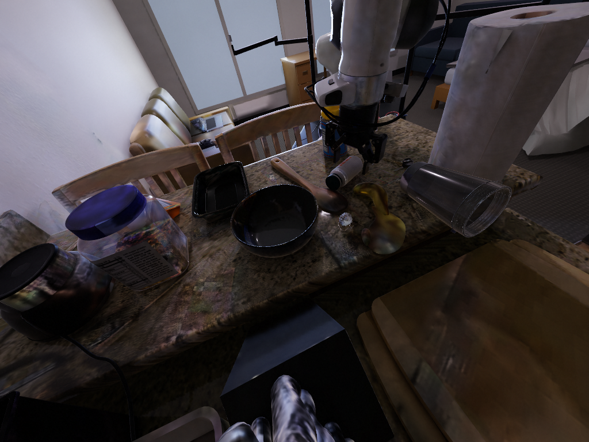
**Question:** Find the real distance, not the image one, between the black tray at <209, 194> and the point at <557, 396>.
Options: 76.8 centimeters | 254.8 centimeters | 139.9 centimeters
**Answer:** 76.8 centimeters

**Question:** How much distance separates the camera from the white paper towel roll at <491, 132>?
Options: 82.4 centimeters | 56.0 centimeters | 38.1 centimeters
**Answer:** 38.1 centimeters

**Question:** Distance of the clear glass at <467, 193> relative to the dark bowl at <294, 212>?
Options: 50.0 centimeters | 121.2 centimeters | 32.1 centimeters | 77.8 centimeters
**Answer:** 32.1 centimeters

**Question:** what is the distance from camera to the black tray at <209, 194> minus the distance to the clear glass at <467, 193>
Options: 28.4 centimeters | 81.3 centimeters | 48.1 centimeters | 16.8 centimeters
**Answer:** 28.4 centimeters

